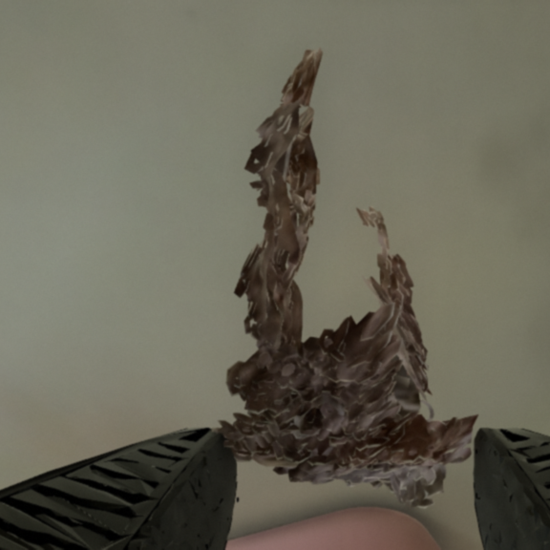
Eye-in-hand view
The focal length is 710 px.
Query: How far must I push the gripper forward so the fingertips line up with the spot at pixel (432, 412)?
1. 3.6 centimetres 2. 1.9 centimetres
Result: 2. 1.9 centimetres
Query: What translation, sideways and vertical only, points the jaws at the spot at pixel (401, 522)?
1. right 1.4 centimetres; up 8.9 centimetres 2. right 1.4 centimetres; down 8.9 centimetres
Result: 2. right 1.4 centimetres; down 8.9 centimetres
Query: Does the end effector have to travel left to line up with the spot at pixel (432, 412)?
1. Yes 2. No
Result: 2. No
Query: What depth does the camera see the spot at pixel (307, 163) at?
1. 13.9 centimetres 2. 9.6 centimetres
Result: 2. 9.6 centimetres
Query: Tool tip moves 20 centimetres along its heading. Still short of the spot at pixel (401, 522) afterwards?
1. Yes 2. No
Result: 2. No
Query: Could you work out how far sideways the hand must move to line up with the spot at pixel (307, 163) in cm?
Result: Left 0.6 centimetres
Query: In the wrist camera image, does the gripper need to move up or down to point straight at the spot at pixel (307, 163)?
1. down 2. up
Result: 2. up
